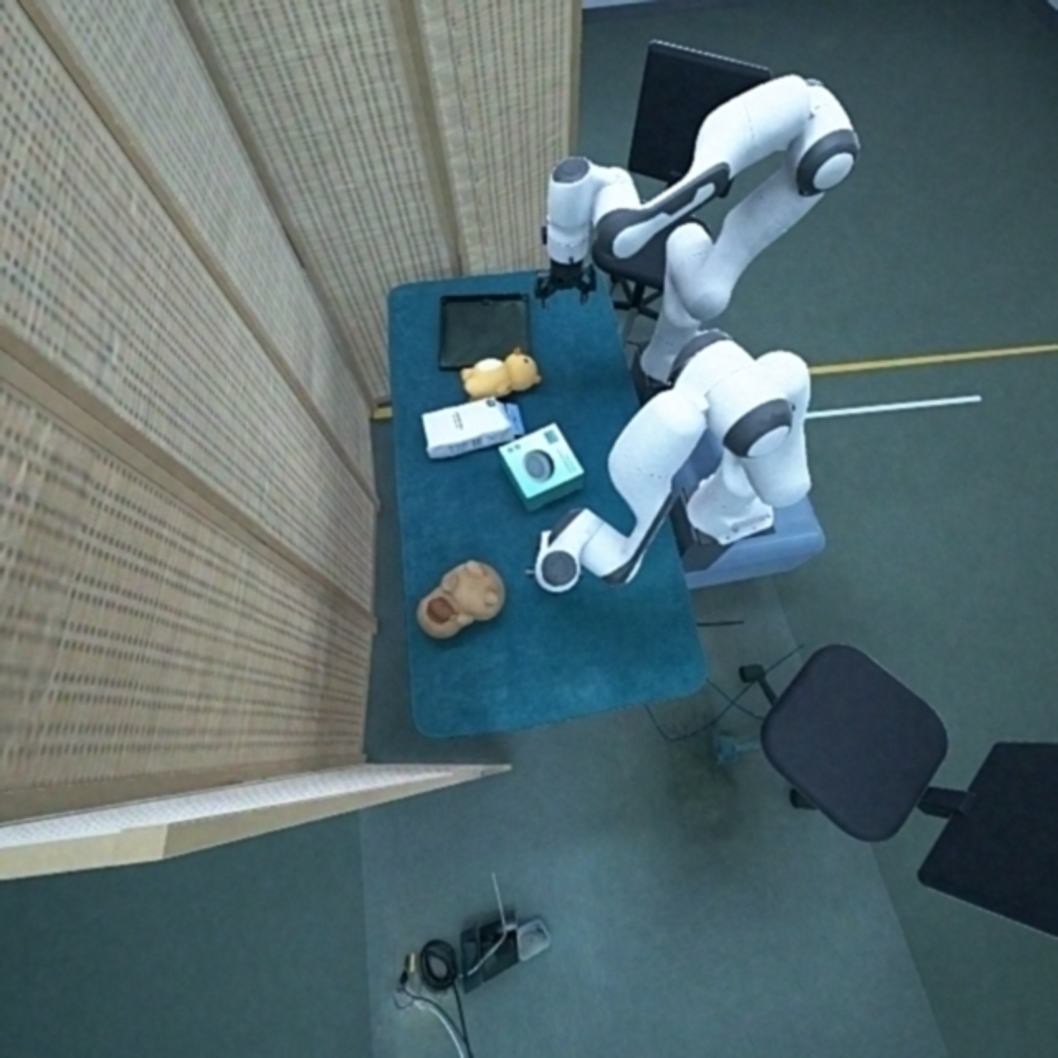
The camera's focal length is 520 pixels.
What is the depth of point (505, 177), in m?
1.65
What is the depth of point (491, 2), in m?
1.25
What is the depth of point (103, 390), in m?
0.75
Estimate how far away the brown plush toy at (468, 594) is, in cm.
120.6
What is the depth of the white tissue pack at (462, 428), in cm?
148.9
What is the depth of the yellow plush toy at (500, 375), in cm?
149.2
